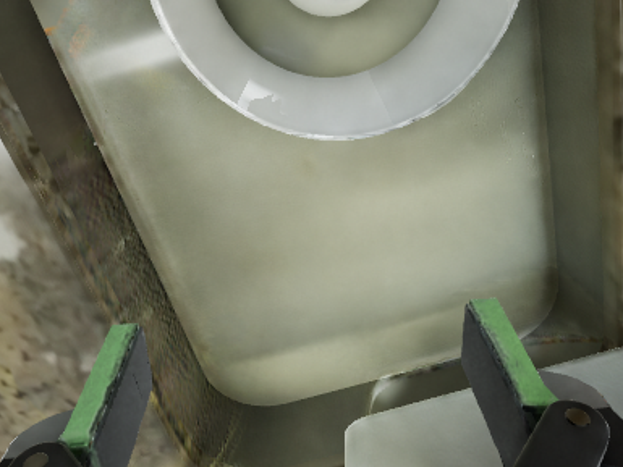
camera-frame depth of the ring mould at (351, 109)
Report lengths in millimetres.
299 mm

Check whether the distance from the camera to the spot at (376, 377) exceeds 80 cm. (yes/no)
no

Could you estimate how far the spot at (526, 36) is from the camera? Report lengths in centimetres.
32.0 cm

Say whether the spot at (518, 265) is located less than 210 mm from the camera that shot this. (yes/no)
no

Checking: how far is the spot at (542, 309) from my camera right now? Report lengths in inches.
16.6 in

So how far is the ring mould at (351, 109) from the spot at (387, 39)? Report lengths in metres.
0.055 m

